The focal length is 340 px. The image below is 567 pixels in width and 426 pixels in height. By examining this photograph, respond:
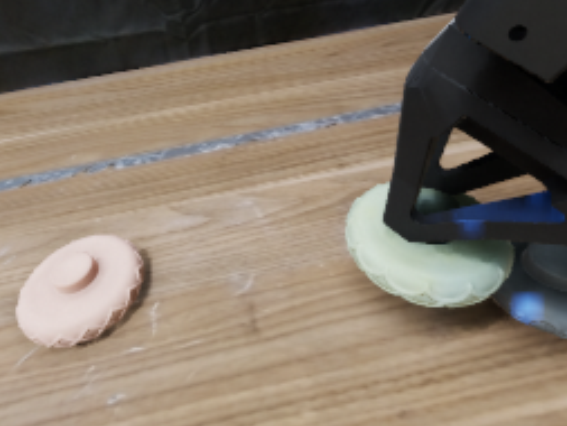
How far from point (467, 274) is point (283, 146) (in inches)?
8.30

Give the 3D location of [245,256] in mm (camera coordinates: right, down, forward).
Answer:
(-29, 26, 232)

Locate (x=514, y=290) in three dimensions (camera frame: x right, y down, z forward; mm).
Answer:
(111, 35, 191)

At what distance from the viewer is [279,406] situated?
0.562 feet

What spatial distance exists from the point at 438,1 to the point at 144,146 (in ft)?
1.72

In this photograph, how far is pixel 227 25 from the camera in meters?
0.49

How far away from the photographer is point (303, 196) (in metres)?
0.27

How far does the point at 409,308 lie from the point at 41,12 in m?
0.57

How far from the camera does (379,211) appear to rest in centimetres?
16.4

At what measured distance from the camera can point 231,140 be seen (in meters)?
0.33

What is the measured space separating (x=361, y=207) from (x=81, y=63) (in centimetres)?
52.2

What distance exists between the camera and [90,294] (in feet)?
0.64

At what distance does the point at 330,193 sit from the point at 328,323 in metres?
0.10

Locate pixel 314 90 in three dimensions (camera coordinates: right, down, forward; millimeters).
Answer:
(32, -151, 396)

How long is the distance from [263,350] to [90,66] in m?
0.51

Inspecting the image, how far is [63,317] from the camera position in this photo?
0.609 ft

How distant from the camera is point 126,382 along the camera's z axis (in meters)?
0.18

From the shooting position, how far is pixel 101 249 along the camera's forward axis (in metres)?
0.22
